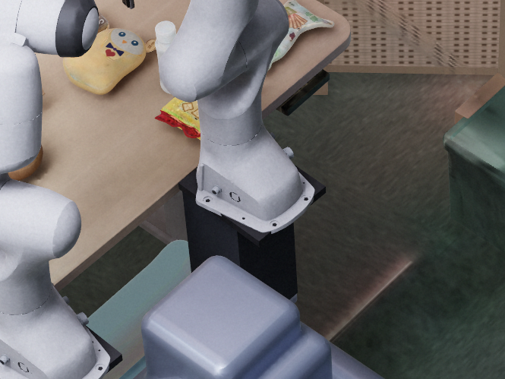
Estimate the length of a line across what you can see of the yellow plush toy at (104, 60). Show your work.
Real size ≈ 16.1 cm
Edges: (73, 84), (139, 36)
Size in pixels = √((139 - 73)² + (84 - 36)²) = 82 px
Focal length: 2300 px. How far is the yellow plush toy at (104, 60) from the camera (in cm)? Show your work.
Distance from the camera = focal length · real size / size in pixels = 2300 · 16.1 / 82 = 451.6 cm
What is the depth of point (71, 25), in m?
3.534
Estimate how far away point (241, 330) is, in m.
3.873
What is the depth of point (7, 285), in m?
3.715
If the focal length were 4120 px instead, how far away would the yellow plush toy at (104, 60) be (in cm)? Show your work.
Distance from the camera = focal length · real size / size in pixels = 4120 · 16.1 / 82 = 808.9 cm
